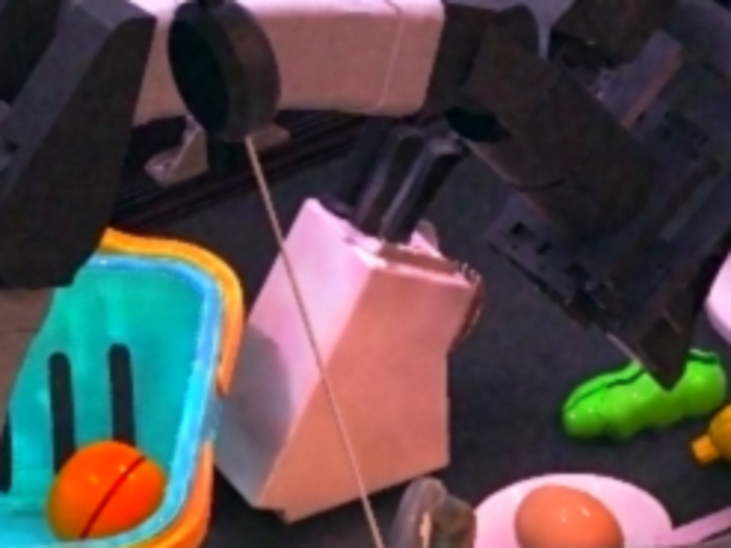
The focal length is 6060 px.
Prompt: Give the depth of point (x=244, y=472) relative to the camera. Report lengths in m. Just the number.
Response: 2.93

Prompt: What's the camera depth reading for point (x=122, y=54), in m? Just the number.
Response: 2.51

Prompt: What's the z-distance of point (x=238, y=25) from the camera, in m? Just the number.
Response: 1.99

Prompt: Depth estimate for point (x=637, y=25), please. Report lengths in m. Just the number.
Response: 2.74

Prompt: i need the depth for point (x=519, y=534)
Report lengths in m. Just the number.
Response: 2.88

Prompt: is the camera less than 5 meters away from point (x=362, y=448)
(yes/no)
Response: Yes

